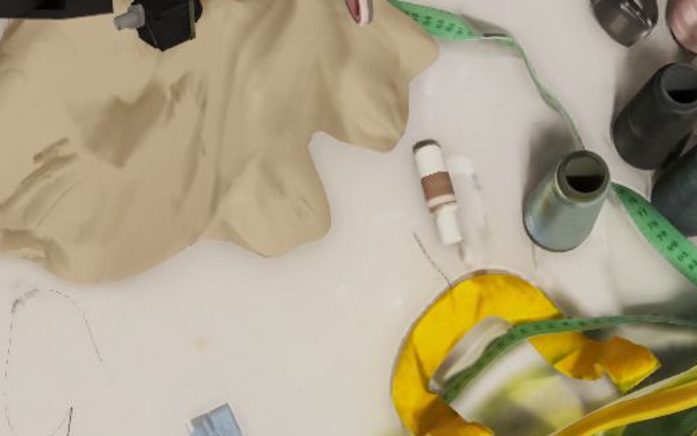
1. Is pixel (106, 8) more in the foreground than pixel (422, 393)? Format: JSON
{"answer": true}
2. How much deeper does the dark teal thread cone seen at (680, 200) sit in the image than pixel (153, 26), in meters? Format: JSON
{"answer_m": 0.193}
3. Can you tell if the pale blue-green thread cone seen at (566, 187) is more than 1.9 meters away from the camera? Format: JSON
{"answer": false}
